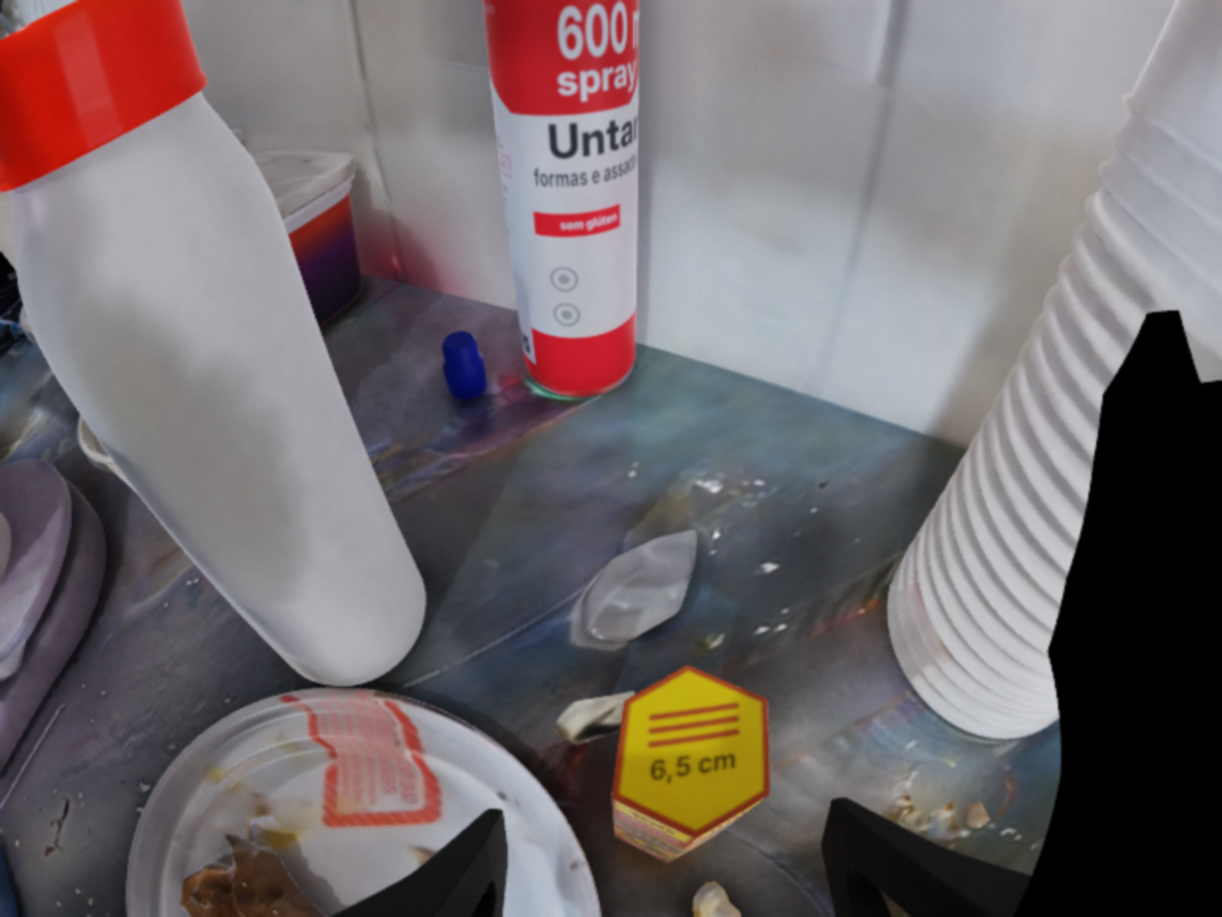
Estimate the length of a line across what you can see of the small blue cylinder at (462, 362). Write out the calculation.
True size ~ 3.4 cm
Endpoints: (455, 332), (471, 397)
Size in the image = sqrt((471 - 455)**2 + (397 - 332)**2) = 67 px
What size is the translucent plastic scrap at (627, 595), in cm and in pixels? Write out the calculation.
True size ~ 5.3 cm
Endpoints: (580, 623), (695, 557)
Size in the image = sqrt((695 - 580)**2 + (623 - 557)**2) = 133 px
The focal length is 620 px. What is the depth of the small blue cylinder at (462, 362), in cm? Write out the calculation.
Depth = focal length * true size / size in the image = 620 * 3.4 / 67 = 31.5 cm
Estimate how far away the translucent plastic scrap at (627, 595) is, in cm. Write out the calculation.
Depth = focal length * true size / size in the image = 620 * 5.3 / 133 = 24.7 cm
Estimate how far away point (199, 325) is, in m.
0.100
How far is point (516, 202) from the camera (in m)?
0.242
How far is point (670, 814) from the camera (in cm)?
11.3
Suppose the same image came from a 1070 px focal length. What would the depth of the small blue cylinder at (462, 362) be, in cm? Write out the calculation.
Depth = focal length * true size / size in the image = 1070 * 3.4 / 67 = 54.3 cm
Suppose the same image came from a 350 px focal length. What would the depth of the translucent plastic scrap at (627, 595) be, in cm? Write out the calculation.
Depth = focal length * true size / size in the image = 350 * 5.3 / 133 = 13.9 cm
